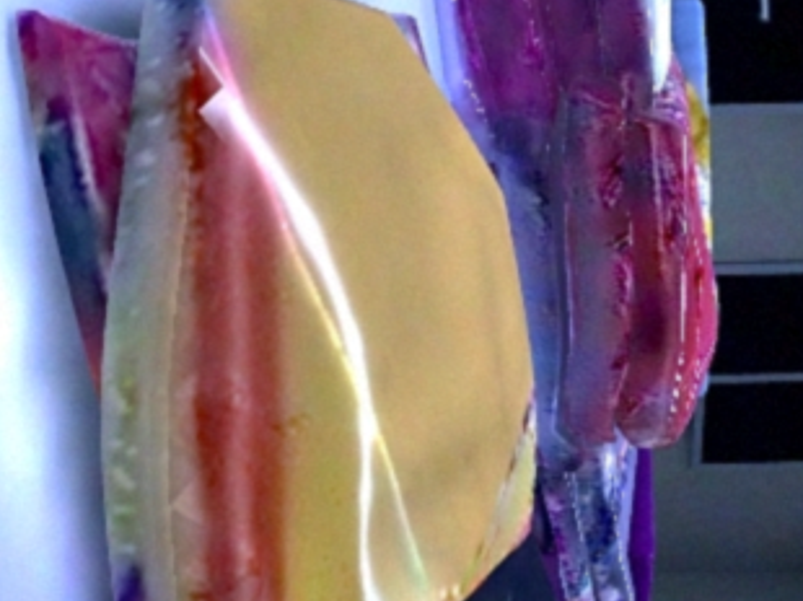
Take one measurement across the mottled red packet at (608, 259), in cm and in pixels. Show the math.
True size ≈ 5.7 cm
Edges: (567, 259), (632, 259)
Size in the image = 632 - 567 = 65 px
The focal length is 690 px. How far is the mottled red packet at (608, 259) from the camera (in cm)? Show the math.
Depth = focal length * true size / size in the image = 690 * 5.7 / 65 = 60.5 cm
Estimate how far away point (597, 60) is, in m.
0.561
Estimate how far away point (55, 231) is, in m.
0.173
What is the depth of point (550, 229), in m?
0.605
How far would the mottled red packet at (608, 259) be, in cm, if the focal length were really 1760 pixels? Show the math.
Depth = focal length * true size / size in the image = 1760 * 5.7 / 65 = 154.3 cm
